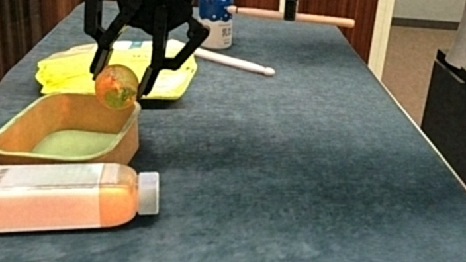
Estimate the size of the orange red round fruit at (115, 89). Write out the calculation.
Physical size ≈ 4.8 cm
Opposite edges: (111, 108), (121, 64)
Size in the image = sqrt((121 - 111)^2 + (108 - 64)^2) = 45 px
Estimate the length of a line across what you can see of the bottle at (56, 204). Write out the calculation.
Physical size ≈ 6.1 cm
Opposite edges: (55, 164), (58, 229)
Size in the image = sqrt((58 - 55)^2 + (229 - 164)^2) = 65 px
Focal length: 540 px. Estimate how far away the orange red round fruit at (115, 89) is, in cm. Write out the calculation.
Distance from the camera = focal length * physical size / size in the image = 540 * 4.8 / 45 = 57.6 cm
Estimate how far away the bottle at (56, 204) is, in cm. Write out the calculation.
Distance from the camera = focal length * physical size / size in the image = 540 * 6.1 / 65 = 50.7 cm
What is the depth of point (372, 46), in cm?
226.1
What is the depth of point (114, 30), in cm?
56.0
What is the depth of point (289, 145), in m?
0.719
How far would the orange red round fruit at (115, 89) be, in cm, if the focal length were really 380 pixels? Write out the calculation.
Distance from the camera = focal length * physical size / size in the image = 380 * 4.8 / 45 = 40.5 cm
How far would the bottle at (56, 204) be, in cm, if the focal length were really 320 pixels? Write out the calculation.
Distance from the camera = focal length * physical size / size in the image = 320 * 6.1 / 65 = 30.0 cm
